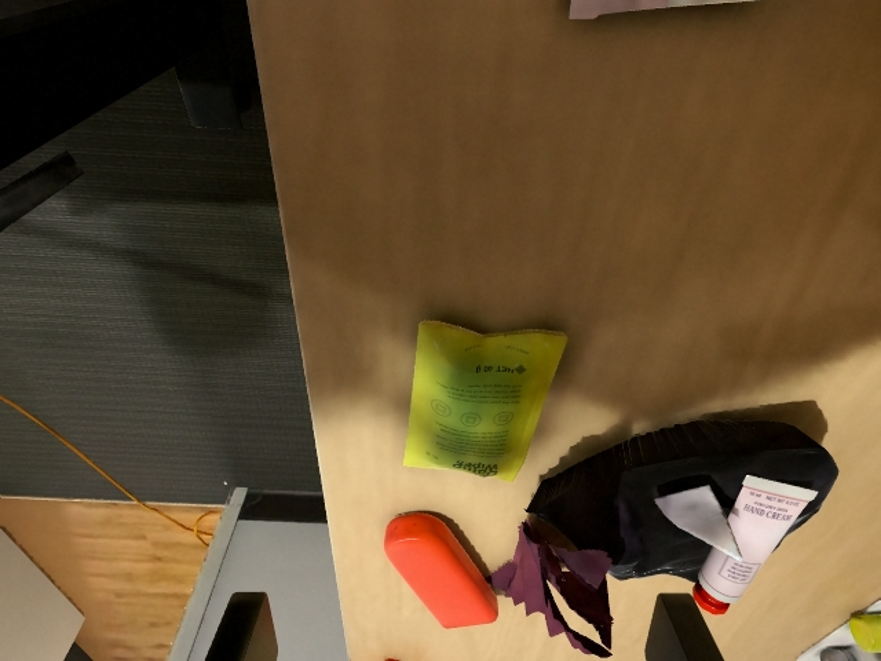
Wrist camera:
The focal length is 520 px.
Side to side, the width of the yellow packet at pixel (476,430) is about 5.9 cm.
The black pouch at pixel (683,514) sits 23.1 cm from the camera.
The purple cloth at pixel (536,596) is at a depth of 29.5 cm.
